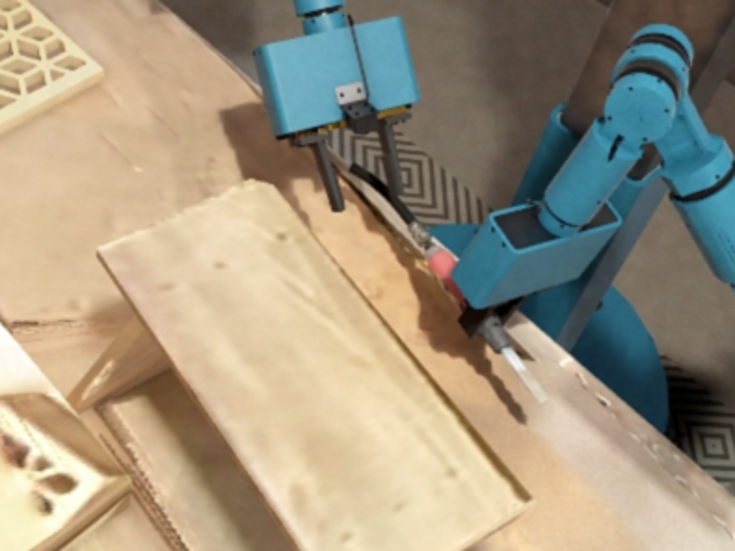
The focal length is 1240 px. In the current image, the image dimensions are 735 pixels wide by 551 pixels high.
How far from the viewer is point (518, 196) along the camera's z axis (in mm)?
1546

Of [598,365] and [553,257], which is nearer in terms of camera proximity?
[553,257]

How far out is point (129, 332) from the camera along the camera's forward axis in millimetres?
1078

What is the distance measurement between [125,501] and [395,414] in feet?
0.892

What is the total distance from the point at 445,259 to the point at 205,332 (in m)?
0.291

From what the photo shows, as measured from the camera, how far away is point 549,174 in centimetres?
148.3

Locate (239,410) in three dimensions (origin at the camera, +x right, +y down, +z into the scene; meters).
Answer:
(-0.103, 0.108, 0.999)

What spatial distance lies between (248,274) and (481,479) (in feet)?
0.877

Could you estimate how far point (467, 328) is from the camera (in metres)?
1.195

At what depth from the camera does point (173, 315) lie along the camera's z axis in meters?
1.039

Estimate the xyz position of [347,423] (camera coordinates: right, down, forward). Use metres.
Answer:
(-0.016, 0.121, 1.010)

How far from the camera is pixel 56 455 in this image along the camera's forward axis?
3.584 ft

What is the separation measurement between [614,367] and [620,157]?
0.985 m

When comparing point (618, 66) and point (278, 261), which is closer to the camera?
point (618, 66)

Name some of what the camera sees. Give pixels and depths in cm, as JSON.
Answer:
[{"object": "light wooden lattice panel", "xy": [32, 103], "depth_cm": 136.6}]

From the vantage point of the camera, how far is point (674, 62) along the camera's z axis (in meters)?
0.995

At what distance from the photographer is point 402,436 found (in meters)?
1.013

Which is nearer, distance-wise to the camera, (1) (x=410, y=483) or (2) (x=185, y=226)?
(1) (x=410, y=483)
